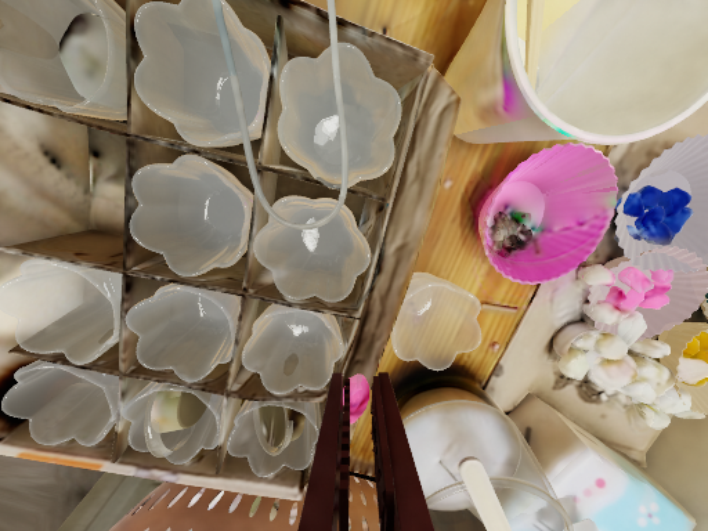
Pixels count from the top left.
**How much distance separates the camera from the spot at [528, 190]? Round it.**
around 18 centimetres

**Roughly how far is the pink cup at [584, 210] from the translucent flower cup at [289, 354] in the actual scene? Round it.**
around 21 centimetres

**Distance of the spot at [642, 208] from the lens? Round it.**
around 18 centimetres

**Given the translucent flower cup at [289, 354] and the spot at [474, 65], return the one farther from the camera.**
the translucent flower cup at [289, 354]

**What is the true 3D distance from the spot at [78, 165] to the spot at [606, 524]? Round it.**
around 41 centimetres

